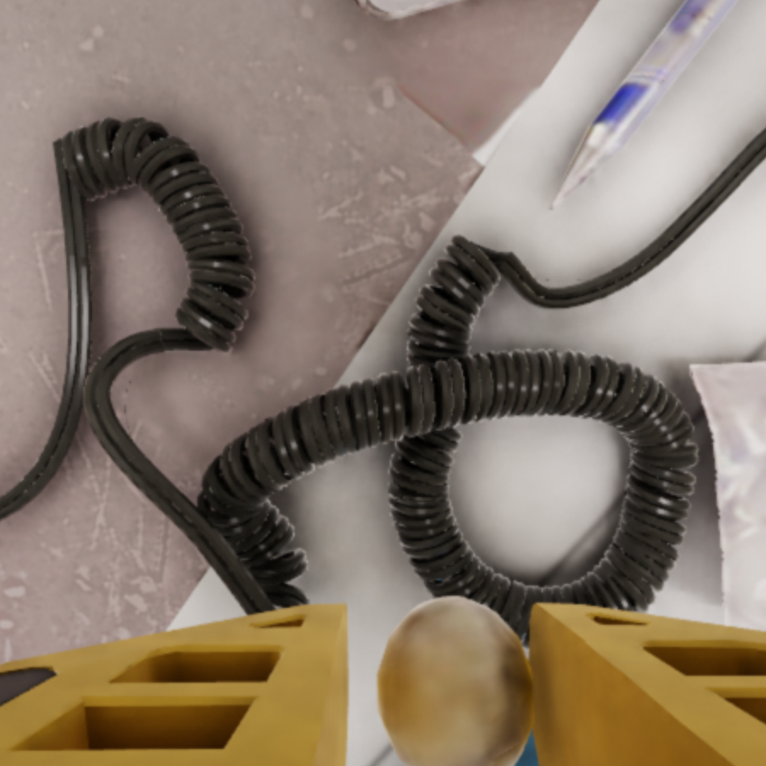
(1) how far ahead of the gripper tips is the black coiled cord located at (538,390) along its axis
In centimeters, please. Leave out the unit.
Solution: 4.6
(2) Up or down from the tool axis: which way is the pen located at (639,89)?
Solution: up
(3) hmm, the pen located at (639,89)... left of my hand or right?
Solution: right
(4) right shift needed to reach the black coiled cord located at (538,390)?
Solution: Yep
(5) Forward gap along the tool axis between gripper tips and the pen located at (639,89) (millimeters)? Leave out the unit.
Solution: 62
